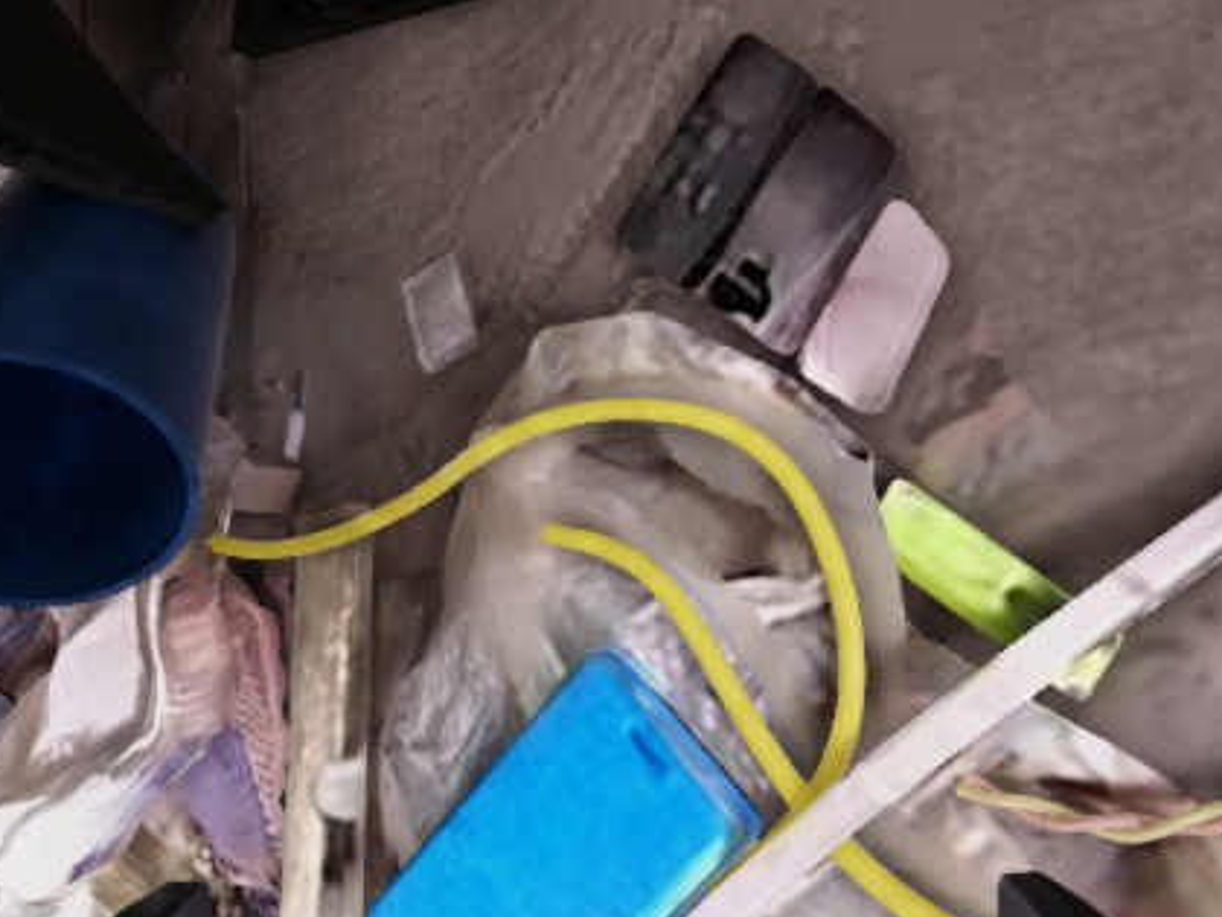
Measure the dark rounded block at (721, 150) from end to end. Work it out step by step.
Physical size ≈ 8.3 cm
Endpoints: (652, 273), (779, 49)
Size in the image = √((779 - 652)² + (273 - 49)²) = 257 px
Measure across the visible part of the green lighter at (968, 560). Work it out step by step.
Physical size ≈ 2.2 cm
Endpoints: (939, 602), (986, 536)
Size in the image = √((986 - 939)² + (602 - 536)²) = 81 px
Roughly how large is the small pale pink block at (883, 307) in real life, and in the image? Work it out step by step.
Physical size ≈ 5.5 cm
Endpoints: (832, 395), (930, 228)
Size in the image = √((930 - 832)² + (395 - 228)²) = 194 px
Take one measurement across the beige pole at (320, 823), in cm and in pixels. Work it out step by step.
Physical size ≈ 2.9 cm
Endpoints: (285, 822), (363, 825)
Size in the image = √((363 - 285)² + (825 - 822)²) = 78 px
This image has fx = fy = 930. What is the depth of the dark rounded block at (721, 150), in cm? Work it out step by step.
Distance from the camera = focal length × physical size / size in the image = 930 × 8.3 / 257 = 30.0 cm
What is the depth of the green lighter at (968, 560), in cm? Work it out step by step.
Distance from the camera = focal length × physical size / size in the image = 930 × 2.2 / 81 = 25.3 cm
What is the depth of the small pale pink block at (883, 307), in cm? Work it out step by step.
Distance from the camera = focal length × physical size / size in the image = 930 × 5.5 / 194 = 26.4 cm
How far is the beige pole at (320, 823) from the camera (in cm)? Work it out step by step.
Distance from the camera = focal length × physical size / size in the image = 930 × 2.9 / 78 = 34.6 cm
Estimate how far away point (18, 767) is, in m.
0.386
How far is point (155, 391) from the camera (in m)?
0.190
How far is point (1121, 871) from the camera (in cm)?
23.1
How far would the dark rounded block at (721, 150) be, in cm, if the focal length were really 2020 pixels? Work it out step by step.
Distance from the camera = focal length × physical size / size in the image = 2020 × 8.3 / 257 = 65.2 cm
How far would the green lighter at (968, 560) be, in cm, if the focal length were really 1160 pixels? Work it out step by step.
Distance from the camera = focal length × physical size / size in the image = 1160 × 2.2 / 81 = 31.5 cm
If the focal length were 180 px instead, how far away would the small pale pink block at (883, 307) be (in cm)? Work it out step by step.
Distance from the camera = focal length × physical size / size in the image = 180 × 5.5 / 194 = 5.1 cm
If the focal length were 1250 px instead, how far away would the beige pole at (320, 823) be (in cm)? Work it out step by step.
Distance from the camera = focal length × physical size / size in the image = 1250 × 2.9 / 78 = 46.5 cm
